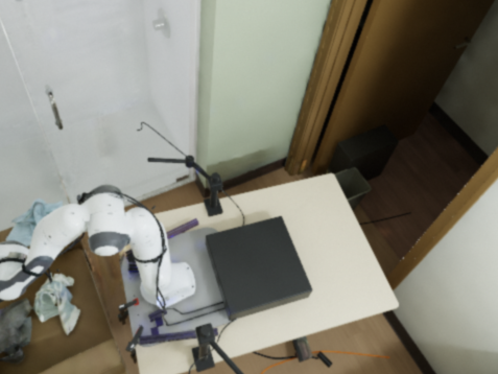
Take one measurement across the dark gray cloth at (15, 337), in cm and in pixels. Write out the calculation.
Actual size ≈ 23.3 cm
Edges: (2, 308), (24, 357)
Size in pixels = √((24 − 2)² + (357 − 308)²) = 54 px
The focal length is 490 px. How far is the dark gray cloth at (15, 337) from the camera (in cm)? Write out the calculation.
Distance = focal length × actual size / size in pixels = 490 × 23.3 / 54 = 211.4 cm
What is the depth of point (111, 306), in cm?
271.2
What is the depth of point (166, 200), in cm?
314.6
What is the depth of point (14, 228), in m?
2.195
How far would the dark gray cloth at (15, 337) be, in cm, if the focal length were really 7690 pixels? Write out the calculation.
Distance = focal length × actual size / size in pixels = 7690 × 23.3 / 54 = 3318.1 cm
